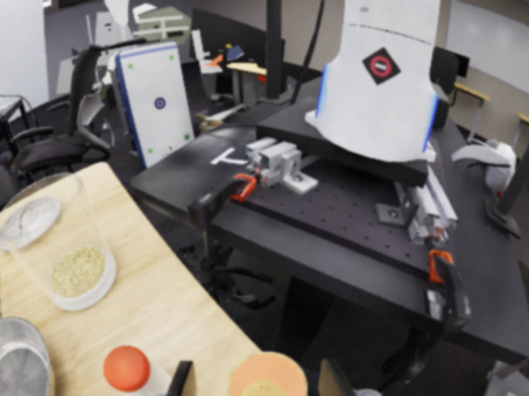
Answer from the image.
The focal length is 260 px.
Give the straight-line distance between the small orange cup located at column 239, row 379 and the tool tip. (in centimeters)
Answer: Something like 1.7 cm.
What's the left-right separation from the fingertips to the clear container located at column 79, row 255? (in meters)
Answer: Approximately 0.136 m left.
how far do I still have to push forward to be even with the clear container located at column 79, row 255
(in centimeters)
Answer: I'd say 5.2 cm.
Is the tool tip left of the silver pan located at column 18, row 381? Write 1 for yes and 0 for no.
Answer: 0
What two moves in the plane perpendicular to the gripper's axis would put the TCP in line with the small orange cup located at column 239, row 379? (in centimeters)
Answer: You'd move 1.0 cm left and 1.2 cm down.
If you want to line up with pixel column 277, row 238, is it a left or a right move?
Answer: Right, no doubt.
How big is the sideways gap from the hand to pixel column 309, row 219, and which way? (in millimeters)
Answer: Just about 62 mm right.
